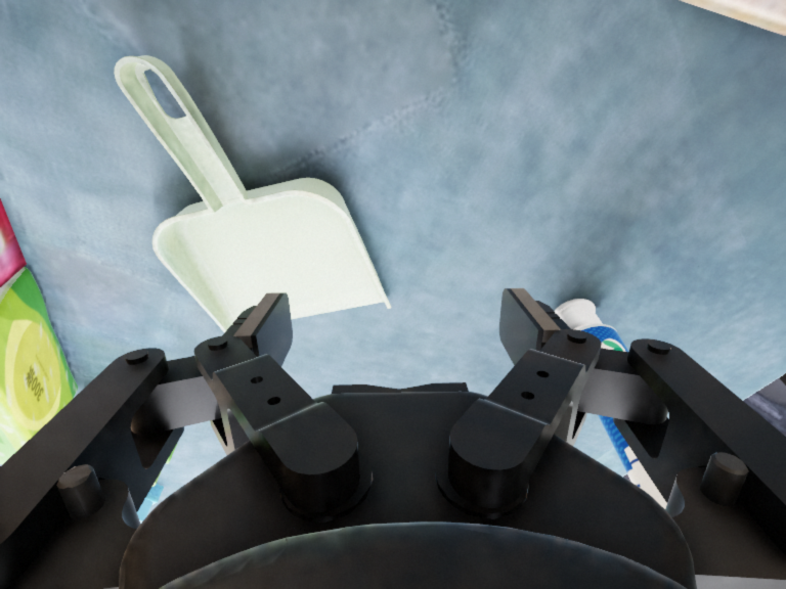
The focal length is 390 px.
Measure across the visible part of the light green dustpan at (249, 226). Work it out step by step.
Physical size ≈ 17.6 cm
Edges: (114, 74), (326, 312)
Apparent size = sqrt((326 - 114)^2 + (312 - 74)^2) = 319 px
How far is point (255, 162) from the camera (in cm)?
21.7
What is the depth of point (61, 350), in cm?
30.8
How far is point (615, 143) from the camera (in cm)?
21.5
